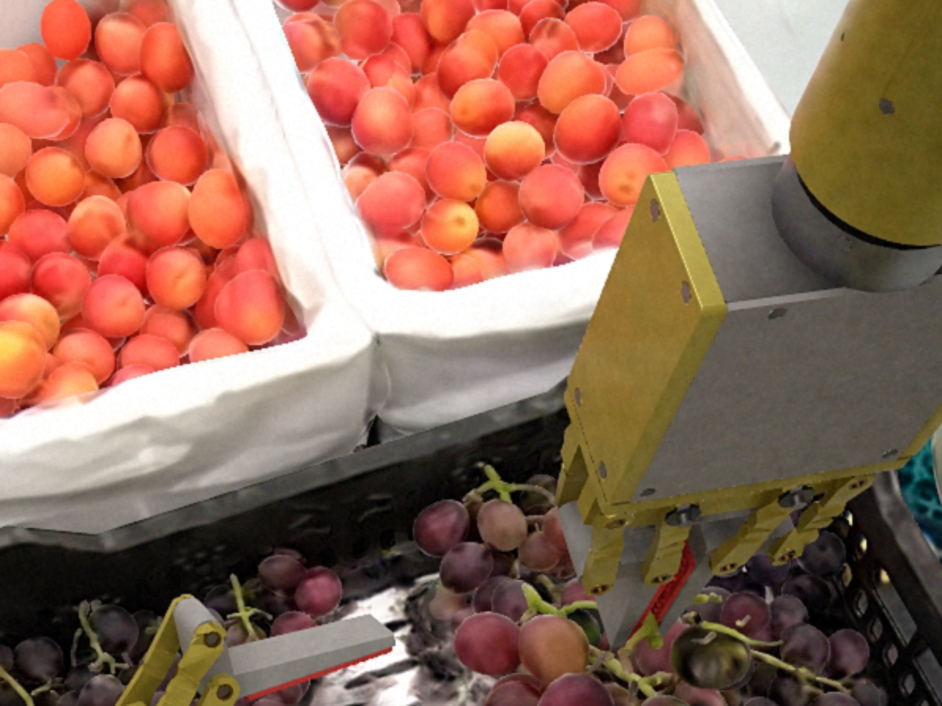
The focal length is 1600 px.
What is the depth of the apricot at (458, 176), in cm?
96.5
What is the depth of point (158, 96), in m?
1.030
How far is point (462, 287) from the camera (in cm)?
90.2
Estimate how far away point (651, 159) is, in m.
0.938
